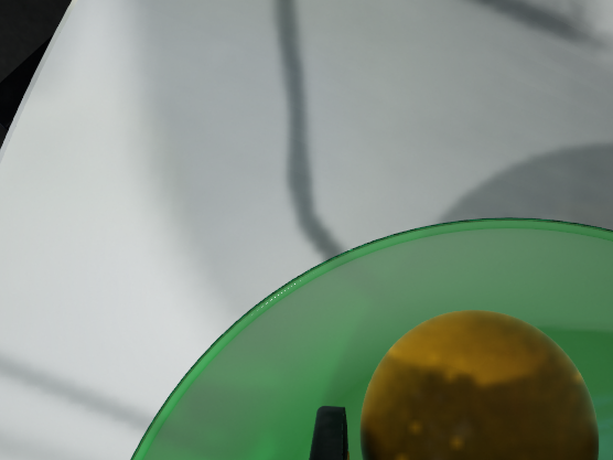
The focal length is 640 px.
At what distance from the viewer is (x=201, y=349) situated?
20.3 cm

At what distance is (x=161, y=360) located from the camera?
0.203 m

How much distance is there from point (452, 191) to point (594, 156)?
4.8 cm

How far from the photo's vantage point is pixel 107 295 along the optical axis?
0.208 meters

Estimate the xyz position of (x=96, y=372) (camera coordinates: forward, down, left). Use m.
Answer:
(0.204, 0.044, 0.066)

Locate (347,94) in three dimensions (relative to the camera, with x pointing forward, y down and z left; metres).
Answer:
(0.214, -0.045, -0.014)

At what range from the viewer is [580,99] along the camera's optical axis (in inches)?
8.22

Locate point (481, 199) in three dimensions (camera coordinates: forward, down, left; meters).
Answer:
(0.205, -0.010, -0.056)

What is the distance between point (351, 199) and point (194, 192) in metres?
0.051

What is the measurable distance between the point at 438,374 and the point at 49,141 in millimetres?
151

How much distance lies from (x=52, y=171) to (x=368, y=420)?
5.31 inches

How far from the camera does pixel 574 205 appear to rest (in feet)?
0.665

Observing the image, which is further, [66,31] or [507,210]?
[66,31]

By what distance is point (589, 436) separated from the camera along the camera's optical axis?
0.470ft

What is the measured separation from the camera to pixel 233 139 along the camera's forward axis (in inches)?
8.43

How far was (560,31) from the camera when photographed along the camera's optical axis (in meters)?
0.213

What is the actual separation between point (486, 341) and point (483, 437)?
0.022 m

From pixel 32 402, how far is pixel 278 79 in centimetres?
12.9

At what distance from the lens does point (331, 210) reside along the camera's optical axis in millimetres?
208
